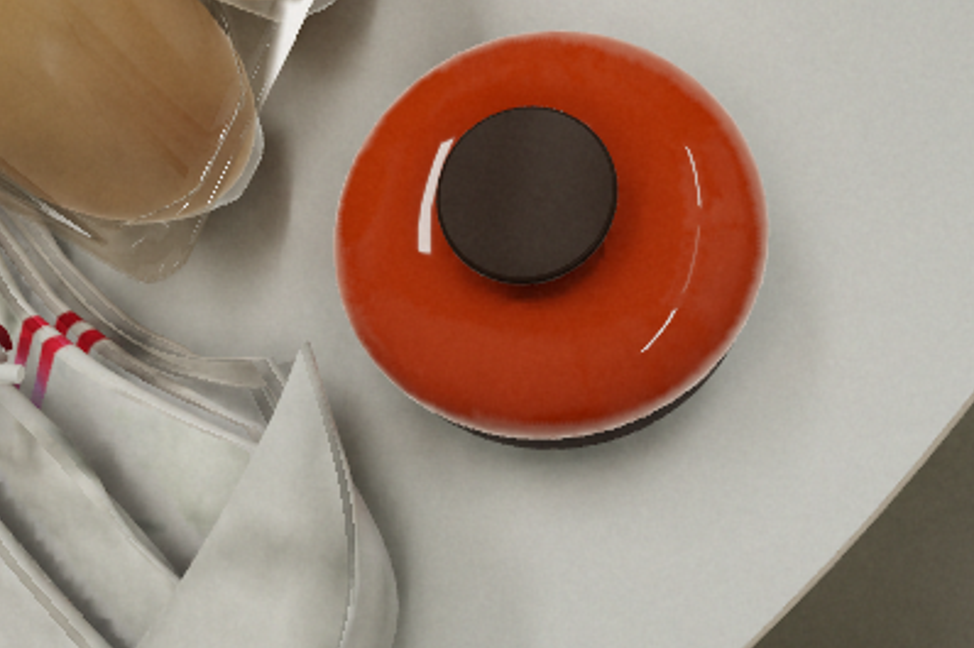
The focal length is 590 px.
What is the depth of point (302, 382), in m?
0.096
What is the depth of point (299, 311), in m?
0.130
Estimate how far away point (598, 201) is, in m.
0.072
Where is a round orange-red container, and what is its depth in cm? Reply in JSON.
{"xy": [517, 262], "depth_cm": 7.4}
